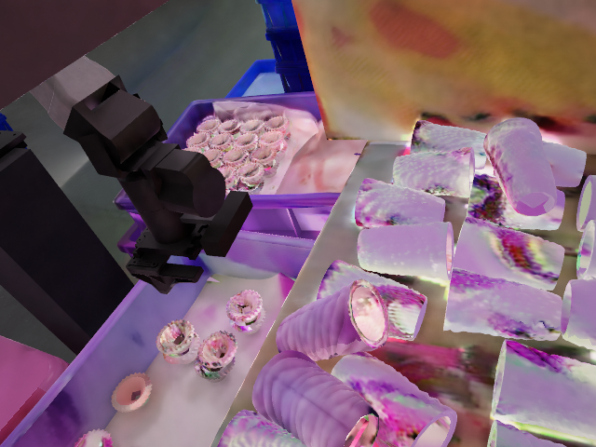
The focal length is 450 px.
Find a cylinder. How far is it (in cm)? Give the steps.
Location: (575, 395)
Opposite edges: (543, 427), (558, 355)
Size in the image = sqrt((558 - 543)**2 + (427 - 355)**2) = 74 px
Actual size ~ 4.7 cm
Distance from the camera = focal length * actual size / size in the image = 450 * 4.7 / 74 = 28.6 cm
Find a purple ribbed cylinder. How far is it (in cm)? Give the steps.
Location: (325, 406)
Opposite edges: (296, 437), (337, 378)
Size in the image = sqrt((337 - 296)**2 + (437 - 378)**2) = 72 px
Actual size ~ 4.5 cm
Distance from the camera = focal length * actual size / size in the image = 450 * 4.5 / 72 = 28.1 cm
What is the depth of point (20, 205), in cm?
75.9
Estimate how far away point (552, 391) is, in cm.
28.4
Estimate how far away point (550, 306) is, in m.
0.331
